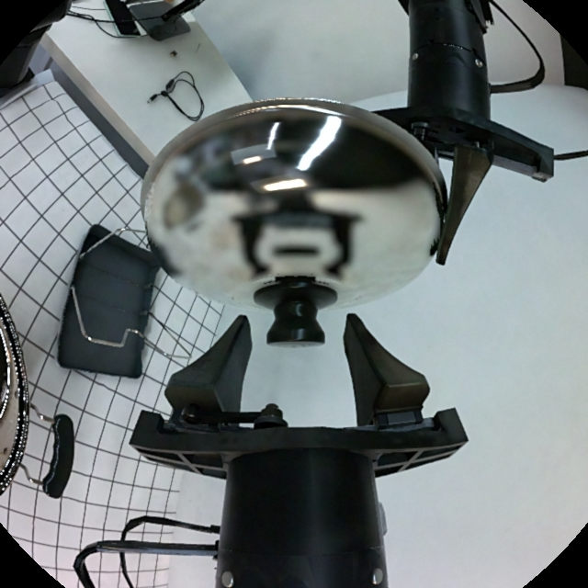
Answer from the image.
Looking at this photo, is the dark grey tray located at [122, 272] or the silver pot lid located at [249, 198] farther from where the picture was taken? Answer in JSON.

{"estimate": "dark grey tray"}

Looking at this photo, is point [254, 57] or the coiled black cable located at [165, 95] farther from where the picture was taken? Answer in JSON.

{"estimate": "point [254, 57]"}

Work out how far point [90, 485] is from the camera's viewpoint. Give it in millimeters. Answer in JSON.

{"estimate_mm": 209}

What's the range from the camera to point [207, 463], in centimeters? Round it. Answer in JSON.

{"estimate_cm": 8}

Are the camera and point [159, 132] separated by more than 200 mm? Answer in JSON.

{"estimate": true}

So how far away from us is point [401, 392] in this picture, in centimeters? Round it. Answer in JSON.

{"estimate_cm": 9}

